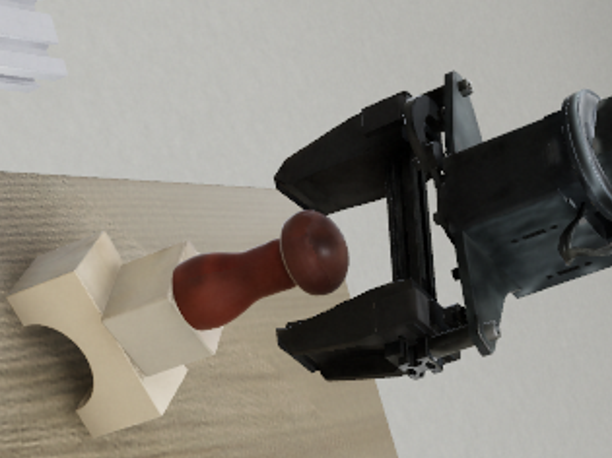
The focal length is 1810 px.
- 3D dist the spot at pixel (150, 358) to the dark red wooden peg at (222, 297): 40 millimetres.
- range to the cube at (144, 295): 590 millimetres.
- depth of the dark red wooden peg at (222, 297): 578 millimetres.
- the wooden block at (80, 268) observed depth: 594 millimetres.
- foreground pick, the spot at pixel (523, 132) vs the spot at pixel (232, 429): The spot at pixel (523, 132).
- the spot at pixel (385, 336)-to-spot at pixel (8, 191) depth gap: 95 millimetres.
